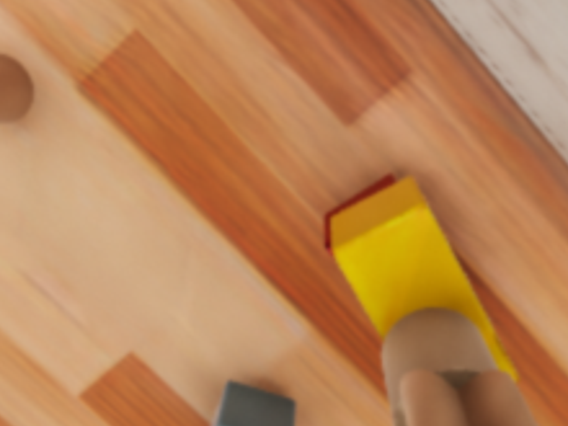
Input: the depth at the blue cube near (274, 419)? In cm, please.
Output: 23.0cm
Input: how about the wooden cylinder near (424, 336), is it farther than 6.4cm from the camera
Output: Yes
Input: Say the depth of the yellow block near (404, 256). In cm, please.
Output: 16.1cm
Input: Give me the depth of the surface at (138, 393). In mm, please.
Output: 249mm
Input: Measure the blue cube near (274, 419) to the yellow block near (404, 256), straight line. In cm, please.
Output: 10.0cm
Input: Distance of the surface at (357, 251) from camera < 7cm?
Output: No
